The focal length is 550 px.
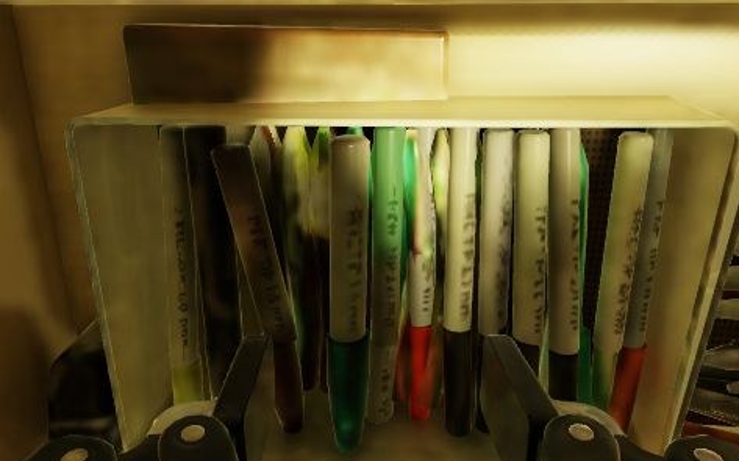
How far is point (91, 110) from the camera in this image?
24.4cm

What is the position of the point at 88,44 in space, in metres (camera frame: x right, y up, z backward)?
(-0.122, 0.081, -0.233)

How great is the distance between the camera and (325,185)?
0.733 feet

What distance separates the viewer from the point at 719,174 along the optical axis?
0.187m

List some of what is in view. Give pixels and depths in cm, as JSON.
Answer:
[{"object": "green marker", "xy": [346, 246], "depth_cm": 20.5}]

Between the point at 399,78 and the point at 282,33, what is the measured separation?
0.049m

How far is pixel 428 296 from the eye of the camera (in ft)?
0.786

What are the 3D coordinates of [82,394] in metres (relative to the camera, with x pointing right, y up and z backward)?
(-0.126, -0.072, -0.242)

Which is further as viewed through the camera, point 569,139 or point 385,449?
point 385,449

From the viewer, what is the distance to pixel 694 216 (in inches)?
8.00

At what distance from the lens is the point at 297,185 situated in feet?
0.734

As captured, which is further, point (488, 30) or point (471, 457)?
point (471, 457)

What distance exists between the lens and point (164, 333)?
0.267m

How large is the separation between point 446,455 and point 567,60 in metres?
0.174

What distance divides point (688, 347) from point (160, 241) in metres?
0.221

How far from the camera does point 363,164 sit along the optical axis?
0.197 metres
